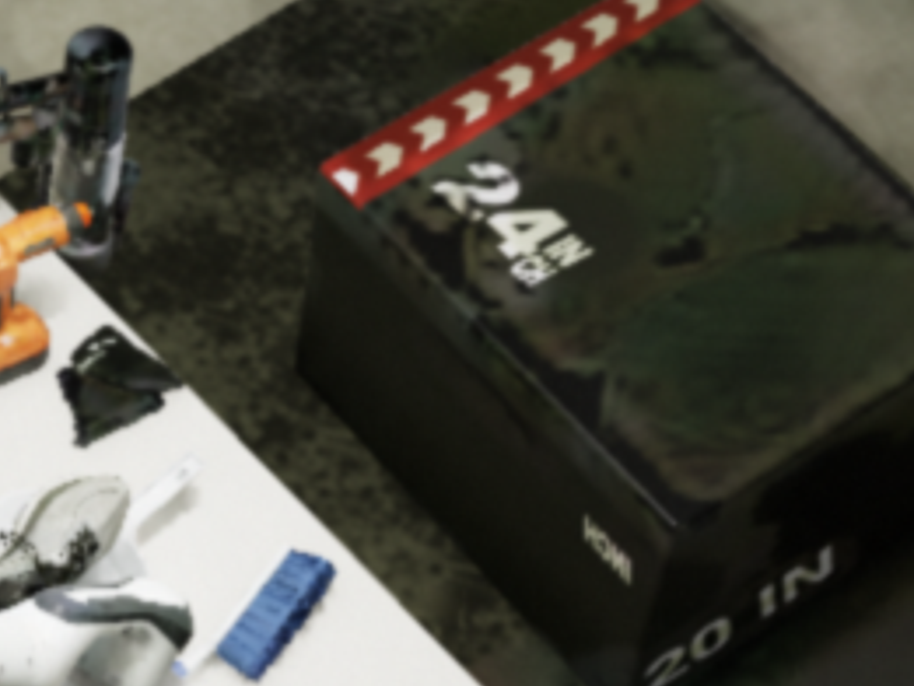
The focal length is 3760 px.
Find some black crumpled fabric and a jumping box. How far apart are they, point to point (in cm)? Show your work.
Black crumpled fabric: at (103, 407), depth ≈ 454.6 cm
Jumping box: at (656, 435), depth ≈ 497.9 cm
Offset in the image plane ≈ 75.0 cm
Depth offset = 497.9 - 454.6 = 43.3 cm
Total distance = sqrt(offset in the image plane^2 + depth offset^2) = sqrt(75.0^2 + 43.3^2) = 86.6 cm
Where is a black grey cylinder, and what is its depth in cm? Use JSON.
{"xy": [78, 96], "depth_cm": 448.7}
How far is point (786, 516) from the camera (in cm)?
511.2
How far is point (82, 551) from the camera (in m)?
4.249
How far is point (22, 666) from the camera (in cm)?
371.1
